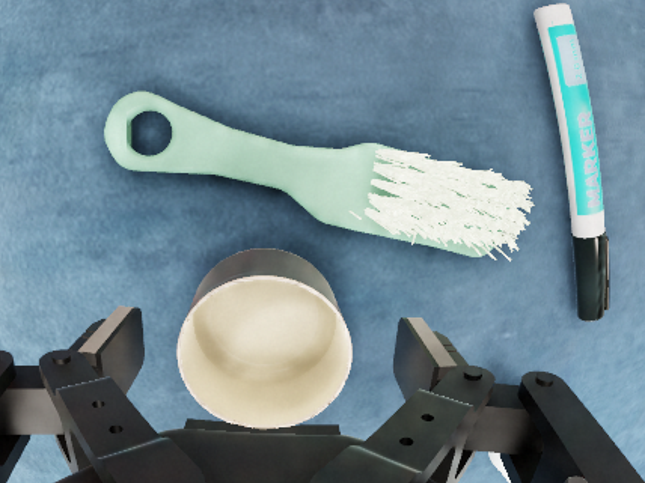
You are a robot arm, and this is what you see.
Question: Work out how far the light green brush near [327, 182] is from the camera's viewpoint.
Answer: It's about 6.5 in away.

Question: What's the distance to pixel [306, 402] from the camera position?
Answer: That's 6.2 in.

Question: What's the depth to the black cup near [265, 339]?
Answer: I'd say 7.0 in.

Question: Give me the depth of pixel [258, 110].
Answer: Roughly 6.5 in.

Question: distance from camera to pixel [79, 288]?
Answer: It's 6.7 in away.

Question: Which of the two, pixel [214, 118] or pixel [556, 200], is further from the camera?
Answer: My answer is pixel [556, 200].

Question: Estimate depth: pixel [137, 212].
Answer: 6.6 in.

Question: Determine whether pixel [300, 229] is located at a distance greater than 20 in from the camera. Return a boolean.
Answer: False

